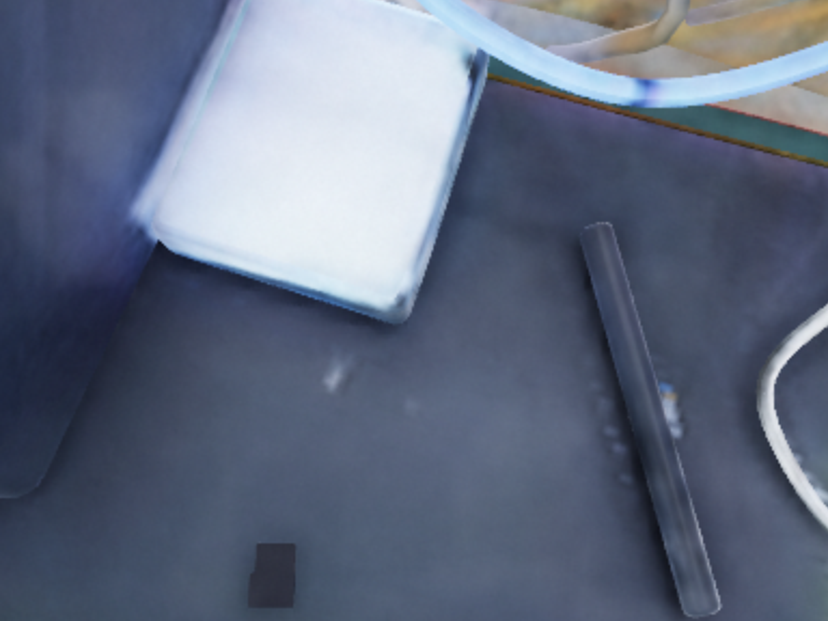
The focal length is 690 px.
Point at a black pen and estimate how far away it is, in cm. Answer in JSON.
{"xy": [675, 520], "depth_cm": 16.3}
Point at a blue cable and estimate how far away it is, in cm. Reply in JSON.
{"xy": [811, 63], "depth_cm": 13.2}
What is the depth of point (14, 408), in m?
0.153
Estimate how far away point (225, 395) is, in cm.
17.8
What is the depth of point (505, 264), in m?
0.185
